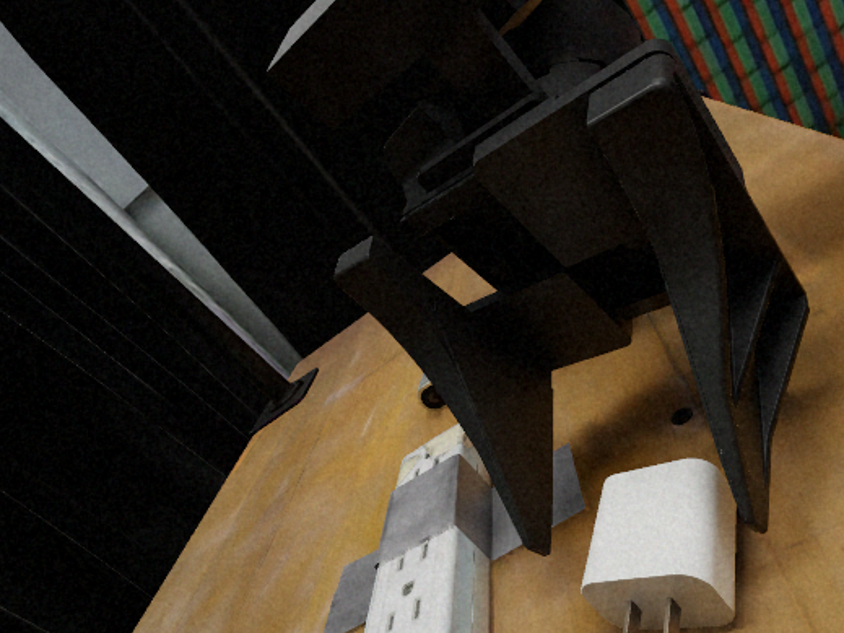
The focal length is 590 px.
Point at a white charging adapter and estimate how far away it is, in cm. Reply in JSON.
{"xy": [682, 545], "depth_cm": 16.5}
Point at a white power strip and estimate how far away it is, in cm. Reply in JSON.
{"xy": [433, 615], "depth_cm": 20.9}
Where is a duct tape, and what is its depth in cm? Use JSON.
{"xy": [428, 508], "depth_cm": 26.2}
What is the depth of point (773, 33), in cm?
75.5
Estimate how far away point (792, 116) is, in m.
0.807
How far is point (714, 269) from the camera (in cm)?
14.9
